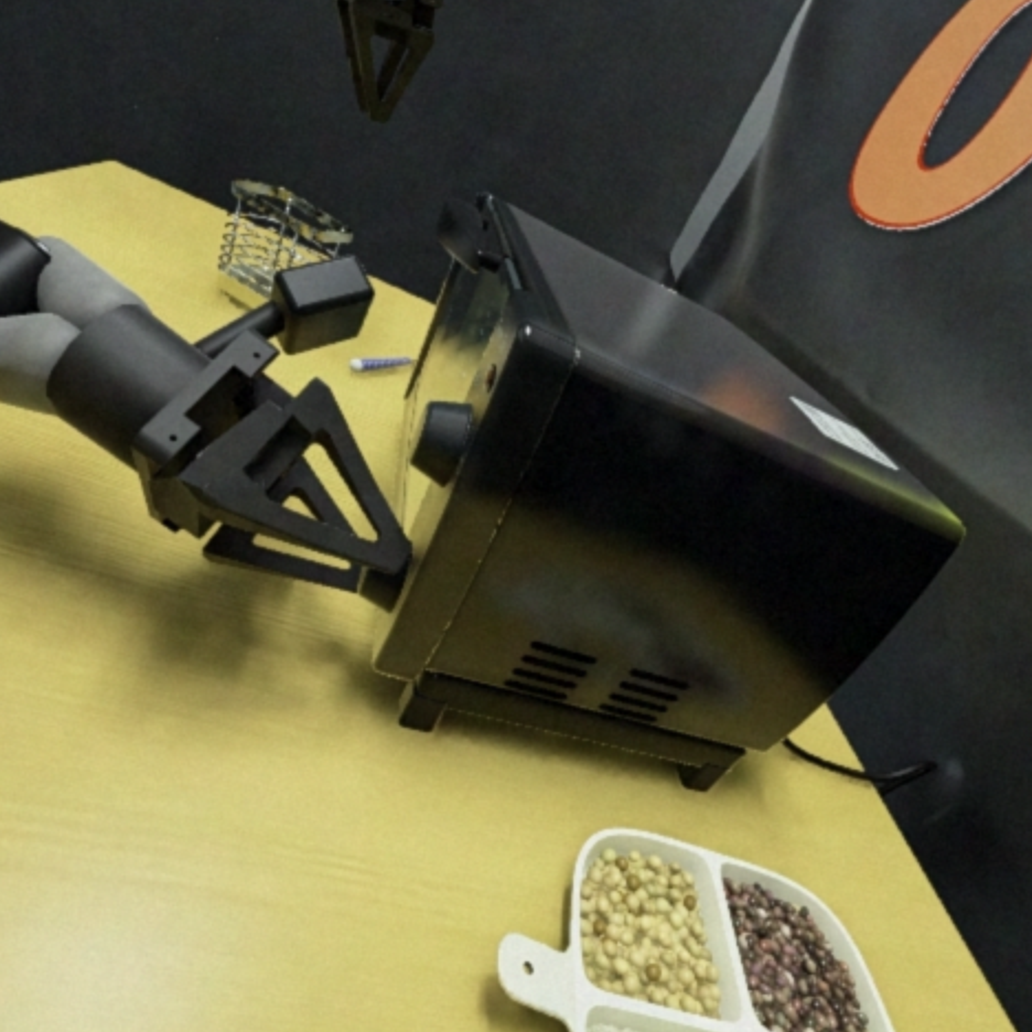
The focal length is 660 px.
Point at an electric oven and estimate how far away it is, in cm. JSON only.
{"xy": [726, 508], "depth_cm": 27.6}
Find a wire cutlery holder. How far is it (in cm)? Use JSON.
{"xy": [232, 283], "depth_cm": 64.1}
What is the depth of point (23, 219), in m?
0.594
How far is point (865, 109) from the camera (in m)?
0.867
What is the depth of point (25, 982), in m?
0.198
